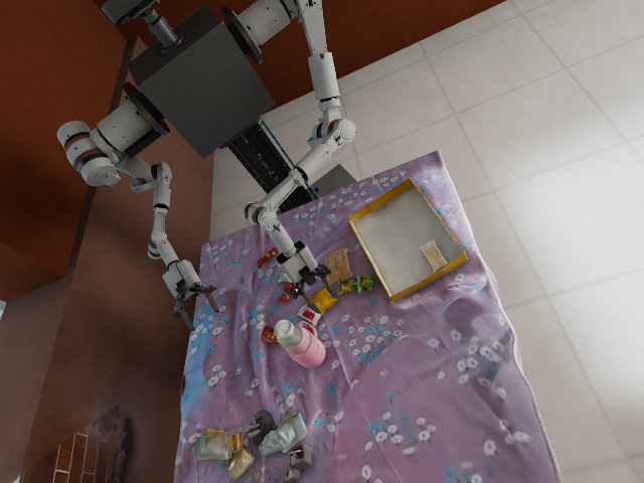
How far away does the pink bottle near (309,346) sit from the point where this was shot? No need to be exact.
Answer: That's 112 centimeters.
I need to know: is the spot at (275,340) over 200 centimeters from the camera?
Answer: no
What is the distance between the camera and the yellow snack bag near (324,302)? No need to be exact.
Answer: 127 centimeters from the camera.
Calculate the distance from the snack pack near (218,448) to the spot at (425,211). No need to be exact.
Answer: It's about 84 centimeters.
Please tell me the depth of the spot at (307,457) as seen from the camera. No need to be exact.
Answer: Around 104 centimeters.
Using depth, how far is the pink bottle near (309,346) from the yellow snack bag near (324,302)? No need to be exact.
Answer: It comes to 18 centimeters.
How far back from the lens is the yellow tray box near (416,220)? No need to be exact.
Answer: It's 129 centimeters away.
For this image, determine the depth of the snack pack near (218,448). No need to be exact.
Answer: Somewhere near 112 centimeters.
